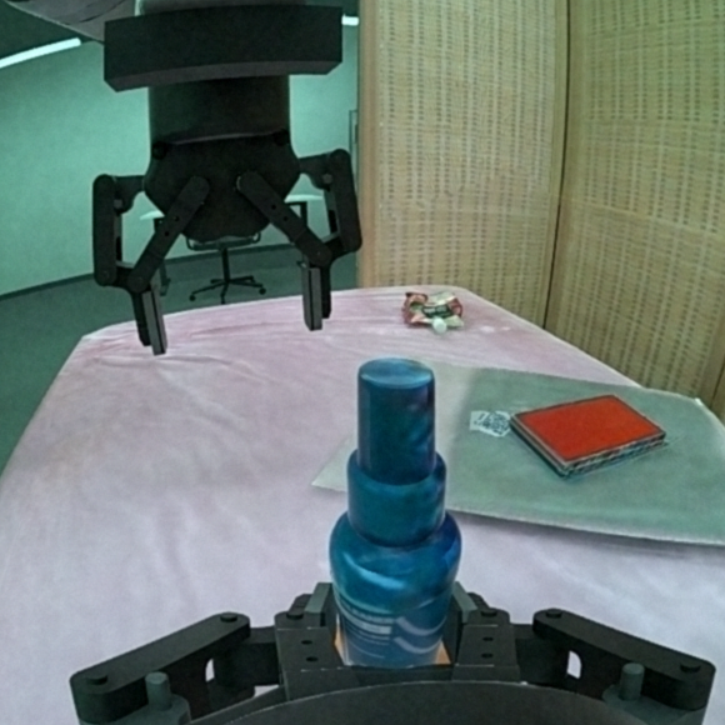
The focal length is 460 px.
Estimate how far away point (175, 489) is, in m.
0.329
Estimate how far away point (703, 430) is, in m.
0.357
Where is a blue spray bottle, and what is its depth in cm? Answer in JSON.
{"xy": [395, 581], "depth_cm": 12.0}
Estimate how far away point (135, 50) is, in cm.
11.2
